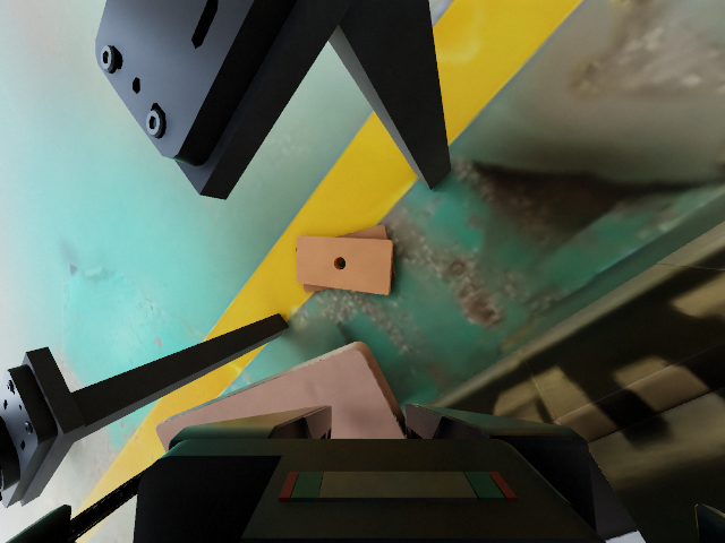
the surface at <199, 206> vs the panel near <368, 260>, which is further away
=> surface at <199, 206>
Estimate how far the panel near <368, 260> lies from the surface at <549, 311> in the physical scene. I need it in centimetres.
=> 29.2
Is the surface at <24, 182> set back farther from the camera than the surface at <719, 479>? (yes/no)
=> yes
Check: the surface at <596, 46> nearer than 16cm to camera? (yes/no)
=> no
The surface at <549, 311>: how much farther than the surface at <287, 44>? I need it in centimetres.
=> 27.9
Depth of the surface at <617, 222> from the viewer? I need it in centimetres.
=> 31.4
